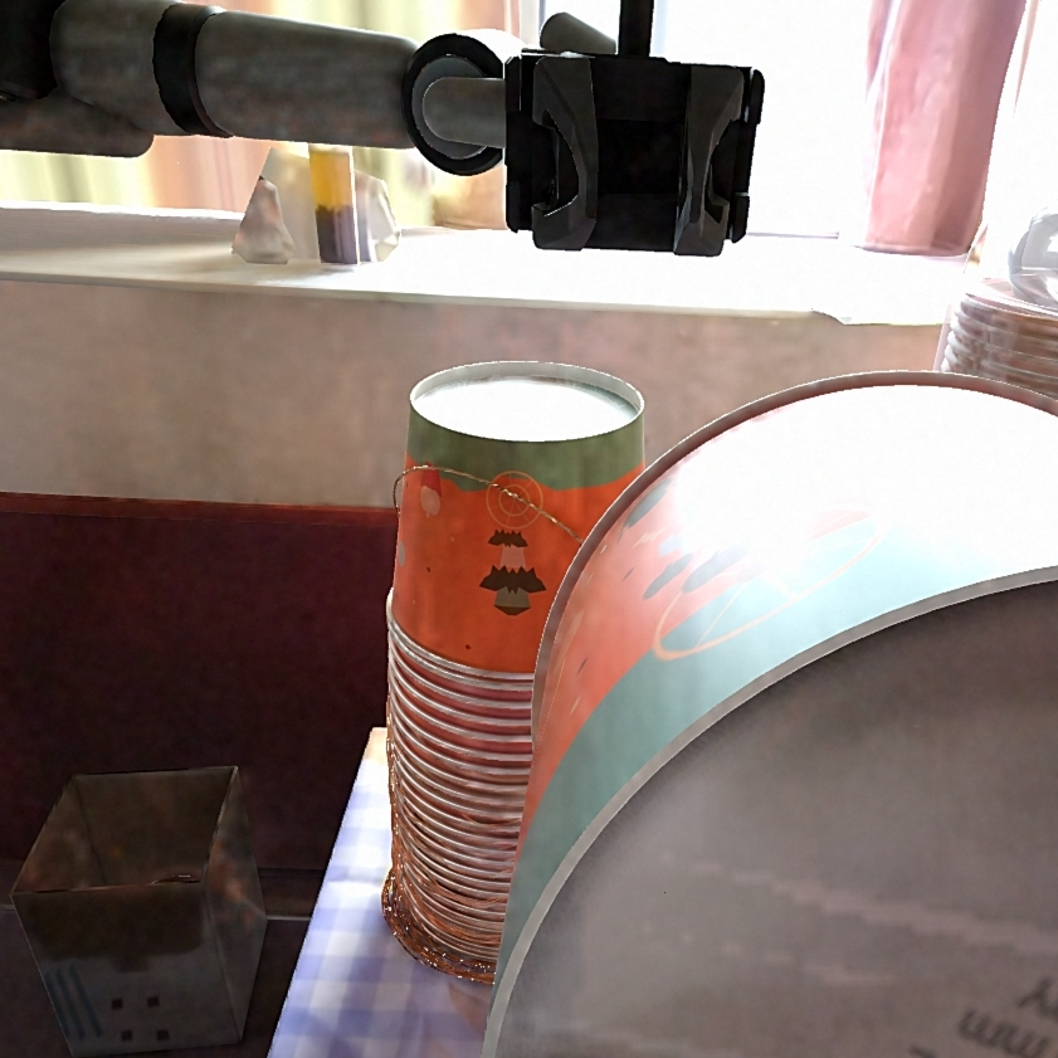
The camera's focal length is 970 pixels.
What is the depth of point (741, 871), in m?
0.103
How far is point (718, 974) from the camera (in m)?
0.106
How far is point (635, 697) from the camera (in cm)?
11.0
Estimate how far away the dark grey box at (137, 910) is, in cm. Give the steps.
Real size ≈ 40.1 cm
Endpoints: (125, 771), (150, 1050)
Size in pixels = √((150 − 125)² + (1050 − 771)²) = 280 px
Depth = focal length × real size ÷ size in pixels = 970 × 40.1 ÷ 280 = 138.9 cm
